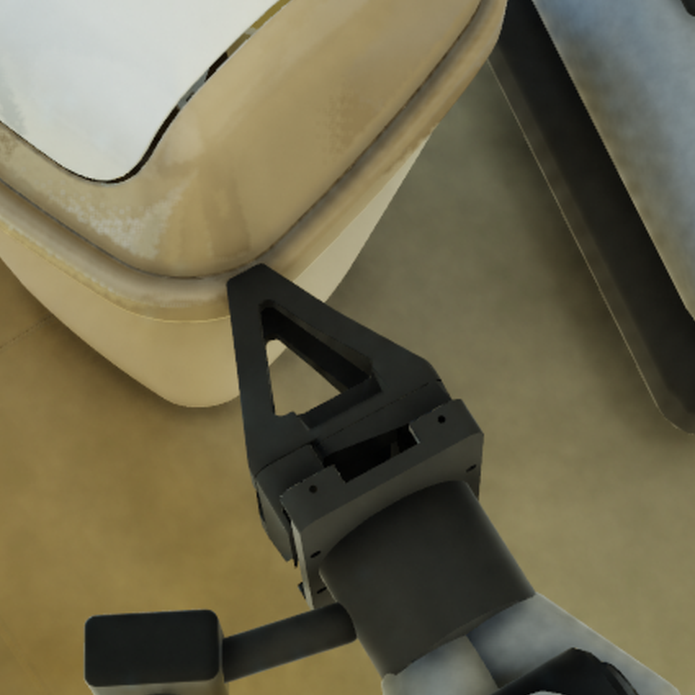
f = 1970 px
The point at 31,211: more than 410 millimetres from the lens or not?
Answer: yes
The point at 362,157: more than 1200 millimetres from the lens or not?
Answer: no
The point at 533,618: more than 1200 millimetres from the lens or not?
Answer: no
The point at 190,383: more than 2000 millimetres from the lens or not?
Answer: no
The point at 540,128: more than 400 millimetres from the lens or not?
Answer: yes
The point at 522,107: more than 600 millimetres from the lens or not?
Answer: yes
